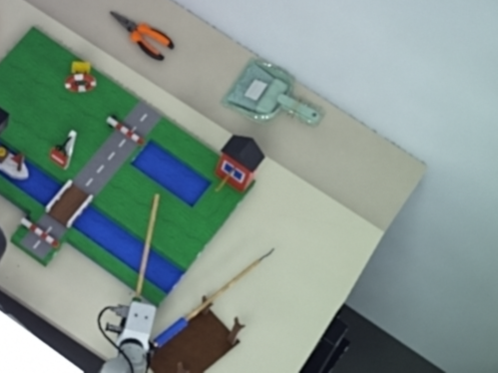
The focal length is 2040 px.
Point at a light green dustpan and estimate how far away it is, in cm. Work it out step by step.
Pixel: (253, 87)
Edge pixels: (235, 78), (322, 119)
Span in pixels = sqrt((322 - 235)^2 + (119 - 78)^2) = 96 px
Actual span ≈ 21.4 cm
Depth = focal length * actual span / span in pixels = 2040 * 21.4 / 96 = 454.8 cm
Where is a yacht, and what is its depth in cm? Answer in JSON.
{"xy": [13, 171], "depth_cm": 426.9}
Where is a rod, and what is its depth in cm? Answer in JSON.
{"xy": [138, 296], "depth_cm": 400.5}
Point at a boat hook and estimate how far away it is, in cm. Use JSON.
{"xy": [176, 326], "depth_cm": 410.6}
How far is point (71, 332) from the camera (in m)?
4.134
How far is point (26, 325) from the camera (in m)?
4.976
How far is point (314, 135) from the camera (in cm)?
443.8
